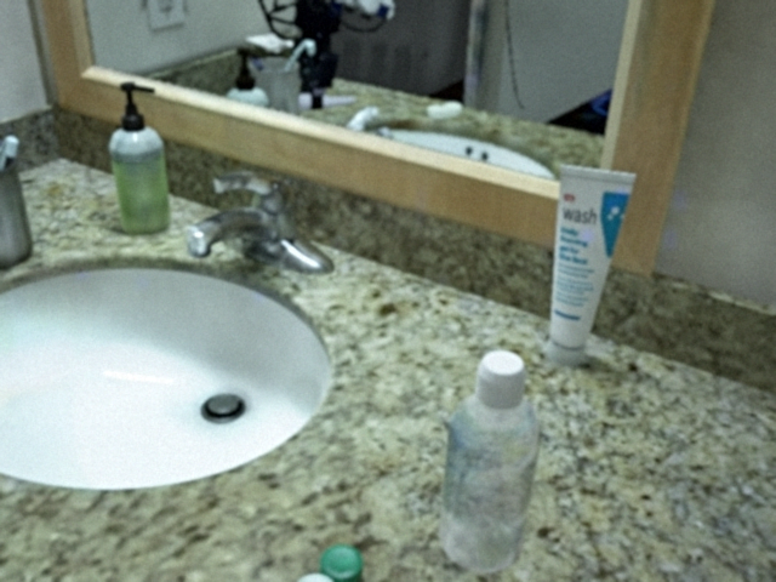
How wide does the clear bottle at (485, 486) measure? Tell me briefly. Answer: I'd put it at 6 centimetres.
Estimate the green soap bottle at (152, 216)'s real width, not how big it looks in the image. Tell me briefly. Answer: I'd say 6 centimetres.
